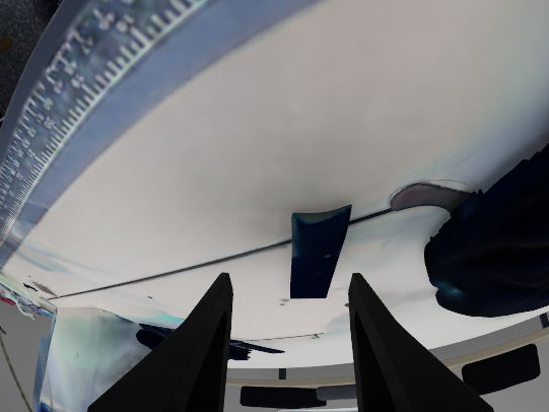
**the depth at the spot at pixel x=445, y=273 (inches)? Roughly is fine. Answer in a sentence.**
Looking through the camera, the spot at pixel x=445, y=273 is about 6 in away.

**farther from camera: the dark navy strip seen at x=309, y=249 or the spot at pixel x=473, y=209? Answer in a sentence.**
As for the dark navy strip seen at x=309, y=249 and the spot at pixel x=473, y=209, the farther away is the dark navy strip seen at x=309, y=249.

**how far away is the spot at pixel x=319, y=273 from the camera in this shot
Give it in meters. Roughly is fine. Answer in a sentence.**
In this image, the depth of the spot at pixel x=319, y=273 is roughly 0.15 m.

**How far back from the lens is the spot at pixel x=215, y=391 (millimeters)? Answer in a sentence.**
From the viewpoint of this photo, the spot at pixel x=215, y=391 is 93 mm away.

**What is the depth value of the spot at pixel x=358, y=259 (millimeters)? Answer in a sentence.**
Seen from the camera, the spot at pixel x=358, y=259 lies at a depth of 144 mm.

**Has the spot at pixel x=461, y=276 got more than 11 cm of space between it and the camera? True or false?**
True.

